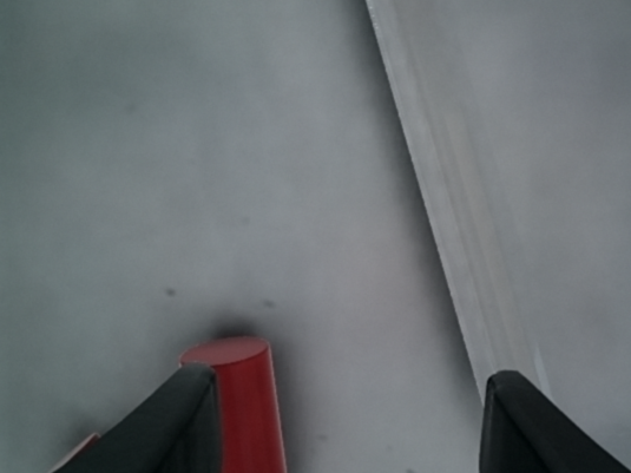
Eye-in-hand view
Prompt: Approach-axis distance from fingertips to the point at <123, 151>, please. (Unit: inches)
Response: roughly 3.4 inches

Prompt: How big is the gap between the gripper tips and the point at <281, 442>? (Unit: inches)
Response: roughly 3.0 inches

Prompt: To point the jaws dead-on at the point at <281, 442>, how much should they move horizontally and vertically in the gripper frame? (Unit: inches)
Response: left: 0.8 inches and down: 1.9 inches

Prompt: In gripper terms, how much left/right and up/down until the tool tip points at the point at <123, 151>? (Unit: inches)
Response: left: 2.4 inches and up: 1.0 inches

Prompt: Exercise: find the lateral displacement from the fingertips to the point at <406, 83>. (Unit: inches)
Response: right: 0.5 inches

